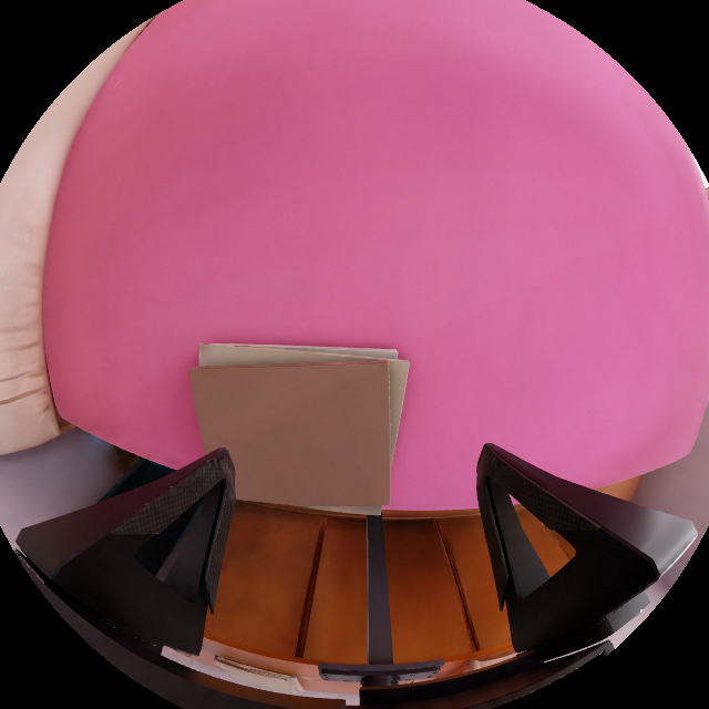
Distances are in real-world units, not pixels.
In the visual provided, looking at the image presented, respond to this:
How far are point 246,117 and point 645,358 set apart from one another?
815 millimetres

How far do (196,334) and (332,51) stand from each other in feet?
1.689

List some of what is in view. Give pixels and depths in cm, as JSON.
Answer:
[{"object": "brown book", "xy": [278, 425], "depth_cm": 29.0}]

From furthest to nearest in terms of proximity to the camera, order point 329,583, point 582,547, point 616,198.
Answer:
point 329,583, point 616,198, point 582,547

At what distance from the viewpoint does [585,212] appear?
0.277 meters

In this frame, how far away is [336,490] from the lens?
30.3 cm

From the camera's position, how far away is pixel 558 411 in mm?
331

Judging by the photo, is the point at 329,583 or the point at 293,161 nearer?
the point at 293,161

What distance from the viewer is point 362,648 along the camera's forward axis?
37.2cm

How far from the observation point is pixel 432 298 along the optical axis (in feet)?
1.024

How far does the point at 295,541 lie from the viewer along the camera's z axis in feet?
2.474

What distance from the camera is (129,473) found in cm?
77.1

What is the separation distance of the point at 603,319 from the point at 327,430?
0.453 metres

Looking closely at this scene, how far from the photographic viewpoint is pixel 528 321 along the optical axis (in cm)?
31.2

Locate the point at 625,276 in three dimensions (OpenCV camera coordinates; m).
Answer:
(0.472, -0.136, 0.289)

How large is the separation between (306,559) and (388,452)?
2.254 ft

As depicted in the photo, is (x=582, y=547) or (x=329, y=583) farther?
(x=329, y=583)

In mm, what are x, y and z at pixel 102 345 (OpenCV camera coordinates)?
(-452, -17, 337)
